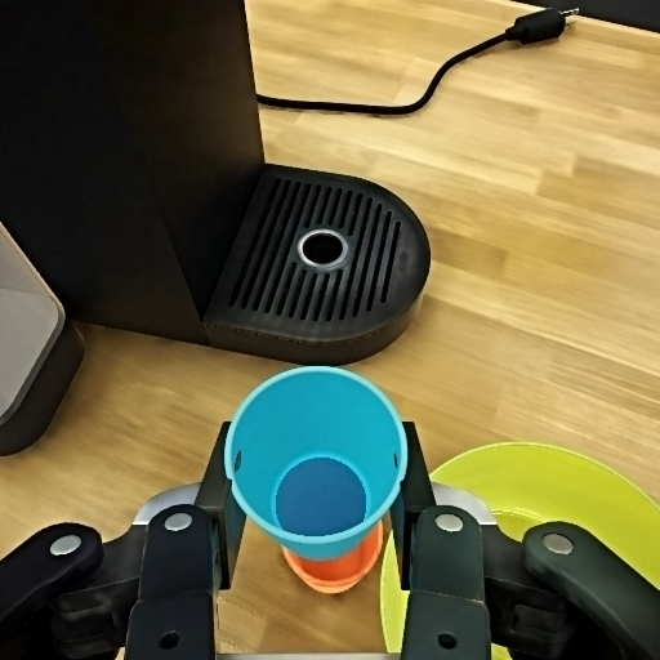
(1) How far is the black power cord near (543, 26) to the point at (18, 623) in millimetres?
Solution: 513 mm
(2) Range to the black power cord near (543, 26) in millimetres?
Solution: 442 mm
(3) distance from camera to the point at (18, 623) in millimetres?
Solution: 85 mm
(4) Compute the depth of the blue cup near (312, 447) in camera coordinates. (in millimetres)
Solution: 170 mm
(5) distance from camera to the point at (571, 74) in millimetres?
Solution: 434 mm
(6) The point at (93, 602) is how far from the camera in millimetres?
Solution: 96 mm
